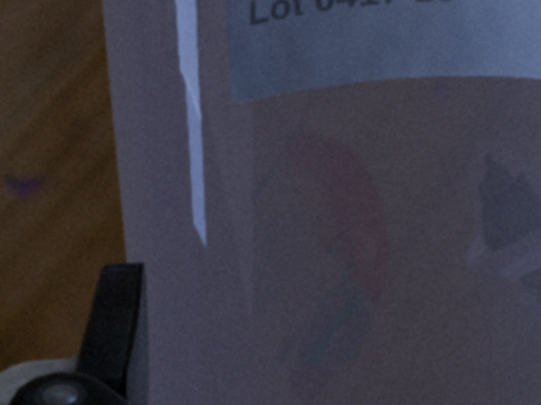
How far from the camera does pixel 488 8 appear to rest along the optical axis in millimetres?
139

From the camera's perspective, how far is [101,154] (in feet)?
0.832

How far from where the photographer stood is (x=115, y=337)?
12.8 cm

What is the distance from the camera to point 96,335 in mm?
128

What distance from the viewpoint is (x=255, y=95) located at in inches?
5.52

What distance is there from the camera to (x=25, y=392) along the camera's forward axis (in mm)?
110
